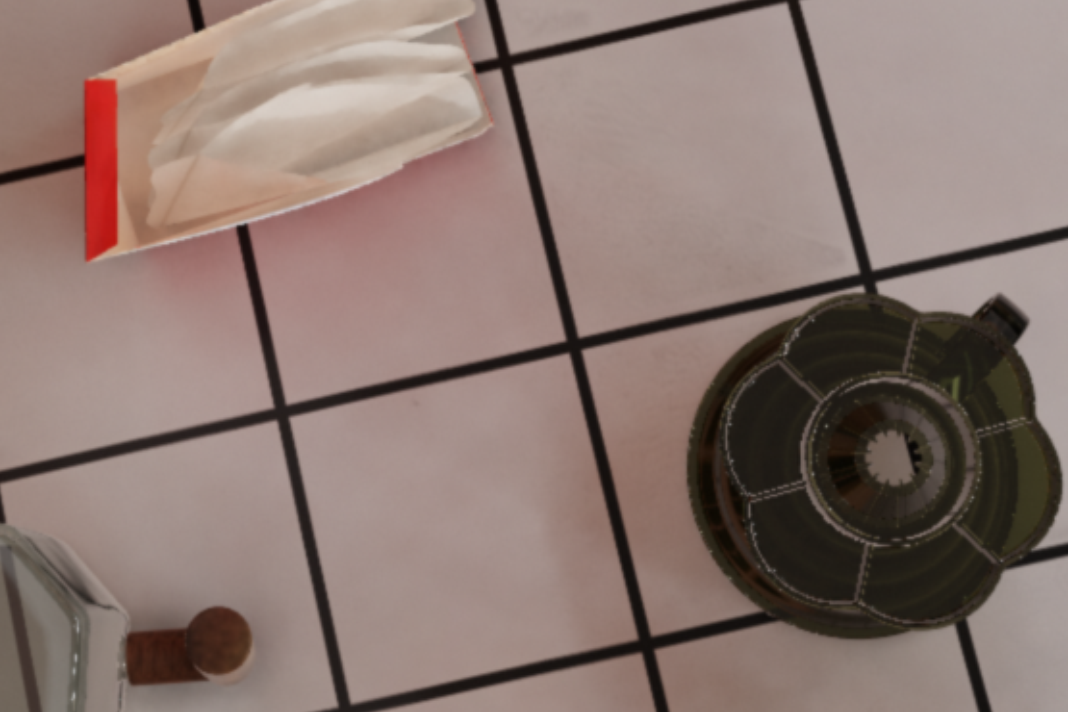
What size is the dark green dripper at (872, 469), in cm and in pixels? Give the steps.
True size ~ 10.0 cm
Opposite edges: (843, 294), (900, 634)
Size in pixels = sqrt((900 - 843)**2 + (634 - 294)**2) = 345 px
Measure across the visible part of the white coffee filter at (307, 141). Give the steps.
True size ~ 2.9 cm
Opposite edges: (295, 94), (319, 186)
Size in pixels = sqrt((319 - 295)**2 + (186 - 94)**2) = 95 px
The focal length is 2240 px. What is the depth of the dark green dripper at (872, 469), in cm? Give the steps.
Distance from the camera = focal length * true size / size in pixels = 2240 * 10.0 / 345 = 64.9 cm
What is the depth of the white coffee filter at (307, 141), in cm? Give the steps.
Distance from the camera = focal length * true size / size in pixels = 2240 * 2.9 / 95 = 68.4 cm
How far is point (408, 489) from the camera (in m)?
0.740
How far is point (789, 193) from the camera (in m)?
0.750
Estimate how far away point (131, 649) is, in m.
0.705
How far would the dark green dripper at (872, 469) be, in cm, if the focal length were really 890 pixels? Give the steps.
Distance from the camera = focal length * true size / size in pixels = 890 * 10.0 / 345 = 25.8 cm
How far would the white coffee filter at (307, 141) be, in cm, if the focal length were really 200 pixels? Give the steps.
Distance from the camera = focal length * true size / size in pixels = 200 * 2.9 / 95 = 6.1 cm
